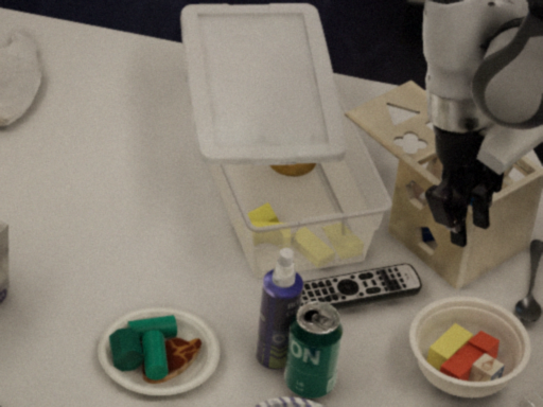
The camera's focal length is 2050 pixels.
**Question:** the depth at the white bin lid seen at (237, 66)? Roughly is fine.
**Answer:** About 2.9 metres.

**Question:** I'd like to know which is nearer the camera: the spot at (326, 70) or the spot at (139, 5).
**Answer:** The spot at (326, 70).

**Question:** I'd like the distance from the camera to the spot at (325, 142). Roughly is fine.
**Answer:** About 2.8 metres.

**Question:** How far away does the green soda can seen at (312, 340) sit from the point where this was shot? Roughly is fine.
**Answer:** About 2.5 metres.

